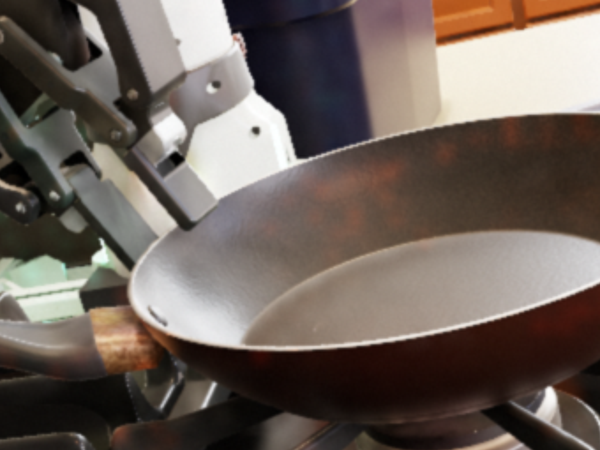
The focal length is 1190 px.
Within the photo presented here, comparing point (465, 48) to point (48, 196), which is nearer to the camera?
point (48, 196)

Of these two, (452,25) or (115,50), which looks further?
(452,25)

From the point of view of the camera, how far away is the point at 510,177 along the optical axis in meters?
0.486

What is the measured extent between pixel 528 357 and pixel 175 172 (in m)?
0.173

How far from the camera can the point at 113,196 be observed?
0.476m

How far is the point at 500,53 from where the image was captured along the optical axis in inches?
56.38

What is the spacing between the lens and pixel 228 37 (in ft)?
2.650

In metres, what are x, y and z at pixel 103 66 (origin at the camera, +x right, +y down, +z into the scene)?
(-0.075, -0.060, 0.451)

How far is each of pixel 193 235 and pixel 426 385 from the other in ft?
0.525

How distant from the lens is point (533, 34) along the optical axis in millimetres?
1480

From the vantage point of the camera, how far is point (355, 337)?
417mm

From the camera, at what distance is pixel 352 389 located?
33.4 cm

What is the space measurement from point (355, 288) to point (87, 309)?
417 millimetres

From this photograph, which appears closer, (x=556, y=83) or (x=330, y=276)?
(x=330, y=276)

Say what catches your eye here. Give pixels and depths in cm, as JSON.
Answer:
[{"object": "pan", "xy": [480, 316], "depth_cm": 41.0}]

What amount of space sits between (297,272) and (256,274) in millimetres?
18

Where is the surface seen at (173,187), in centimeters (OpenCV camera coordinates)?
(-4.8, -1.4, 44.6)

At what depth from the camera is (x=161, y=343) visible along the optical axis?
1.235 feet
